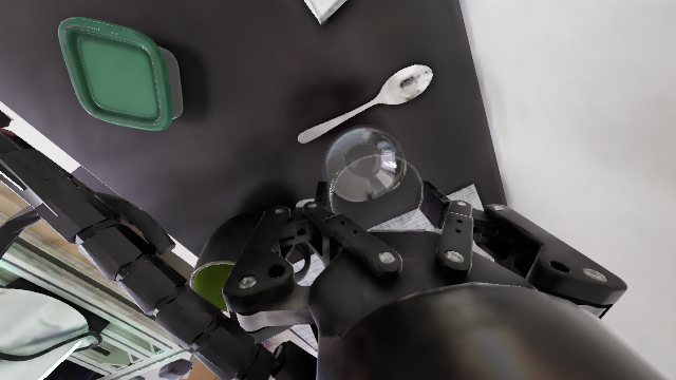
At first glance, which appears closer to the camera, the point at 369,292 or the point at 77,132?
the point at 369,292

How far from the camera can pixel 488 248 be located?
118mm

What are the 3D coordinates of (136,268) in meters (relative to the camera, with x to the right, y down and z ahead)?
(-0.055, 0.022, 0.055)

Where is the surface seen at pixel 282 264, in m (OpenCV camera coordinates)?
(-0.021, 0.028, 0.076)

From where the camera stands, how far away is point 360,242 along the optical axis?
3.21 inches

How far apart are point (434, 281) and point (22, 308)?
59.0 centimetres

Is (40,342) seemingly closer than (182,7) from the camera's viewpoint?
No

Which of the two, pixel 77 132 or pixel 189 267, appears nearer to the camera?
pixel 77 132

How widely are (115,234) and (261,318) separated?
0.050 m

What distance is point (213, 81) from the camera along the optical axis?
9.12 inches

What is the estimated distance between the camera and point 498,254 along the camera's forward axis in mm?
112

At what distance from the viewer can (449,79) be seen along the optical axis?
23.7cm

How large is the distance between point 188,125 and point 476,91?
0.363 meters

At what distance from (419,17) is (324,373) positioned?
0.294 m

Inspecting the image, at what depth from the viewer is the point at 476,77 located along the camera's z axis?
0.778 ft

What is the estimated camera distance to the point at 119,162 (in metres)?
0.271

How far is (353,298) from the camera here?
0.217ft
